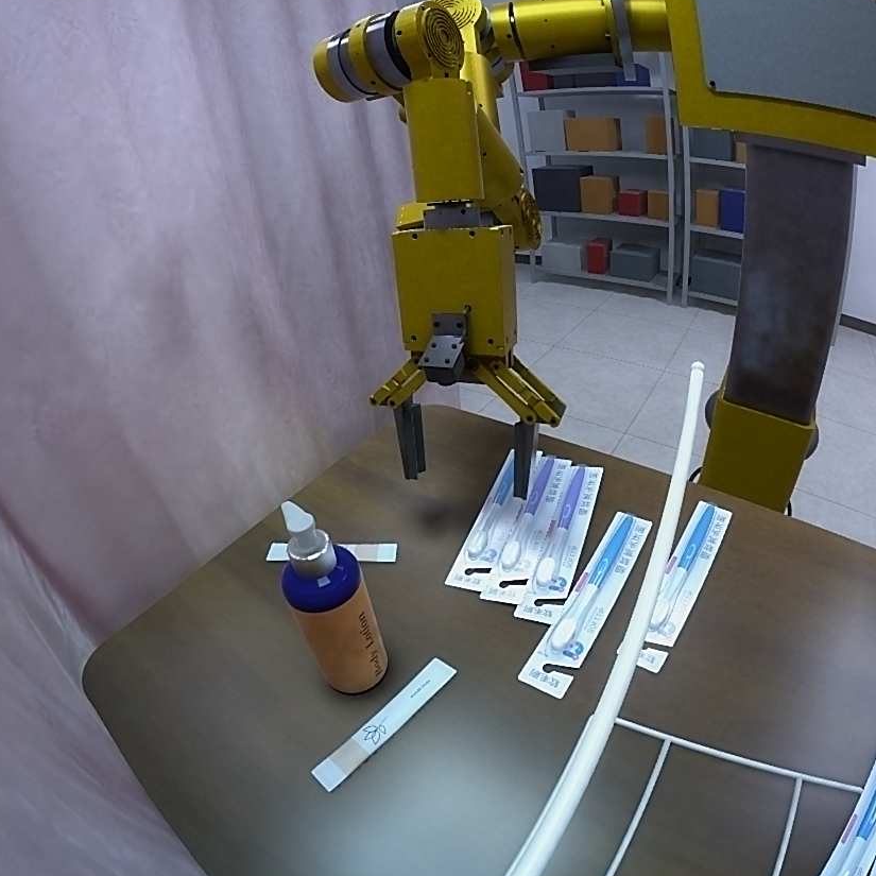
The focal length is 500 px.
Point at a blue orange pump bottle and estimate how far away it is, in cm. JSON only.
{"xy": [350, 641], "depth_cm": 34.0}
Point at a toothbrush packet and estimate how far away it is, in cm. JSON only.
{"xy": [574, 518], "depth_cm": 49.6}
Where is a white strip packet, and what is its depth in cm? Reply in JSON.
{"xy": [426, 683], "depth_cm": 38.1}
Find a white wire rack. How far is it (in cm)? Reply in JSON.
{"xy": [560, 816], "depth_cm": 6.7}
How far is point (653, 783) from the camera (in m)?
0.27
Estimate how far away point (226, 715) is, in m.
0.39
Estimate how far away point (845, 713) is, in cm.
24.9
